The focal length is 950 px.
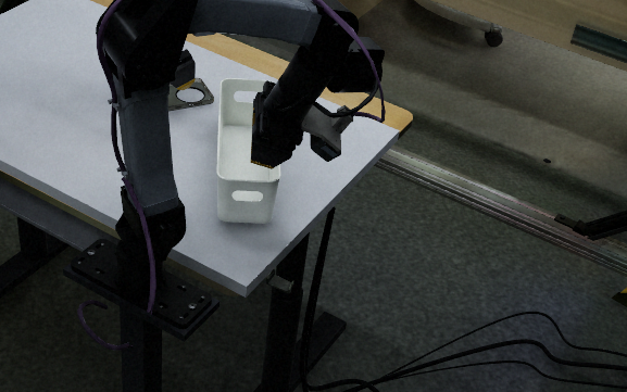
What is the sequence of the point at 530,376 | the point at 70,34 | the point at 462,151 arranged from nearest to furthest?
the point at 70,34 < the point at 530,376 < the point at 462,151

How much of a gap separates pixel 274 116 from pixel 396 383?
967 mm

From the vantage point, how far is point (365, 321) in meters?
2.180

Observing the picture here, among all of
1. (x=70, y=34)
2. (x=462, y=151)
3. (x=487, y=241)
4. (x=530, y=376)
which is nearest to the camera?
(x=70, y=34)

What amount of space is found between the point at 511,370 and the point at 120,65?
1364 millimetres

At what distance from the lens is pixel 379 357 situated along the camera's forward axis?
2100 mm

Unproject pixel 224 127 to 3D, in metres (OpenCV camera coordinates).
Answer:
(-0.154, -0.118, 1.636)

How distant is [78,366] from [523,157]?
4.659ft

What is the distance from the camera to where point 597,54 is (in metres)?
2.572

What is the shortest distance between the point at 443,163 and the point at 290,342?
1039 millimetres

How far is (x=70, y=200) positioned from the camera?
1461 mm

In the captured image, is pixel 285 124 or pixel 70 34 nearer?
pixel 285 124

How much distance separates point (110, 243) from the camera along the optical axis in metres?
1.350

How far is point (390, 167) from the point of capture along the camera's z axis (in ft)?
8.586

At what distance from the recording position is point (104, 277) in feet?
4.252

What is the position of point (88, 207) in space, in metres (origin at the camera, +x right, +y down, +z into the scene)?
(-0.344, 0.018, 1.446)

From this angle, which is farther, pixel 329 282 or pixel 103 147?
pixel 329 282

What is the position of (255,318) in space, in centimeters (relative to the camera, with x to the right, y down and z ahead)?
(-13.1, 28.0, 215.2)

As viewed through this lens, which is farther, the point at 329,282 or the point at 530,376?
the point at 329,282

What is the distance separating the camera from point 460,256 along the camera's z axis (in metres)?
2.389

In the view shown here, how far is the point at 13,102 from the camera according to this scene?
1631 millimetres

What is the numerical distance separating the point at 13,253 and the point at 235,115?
0.875 meters

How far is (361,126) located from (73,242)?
0.542m
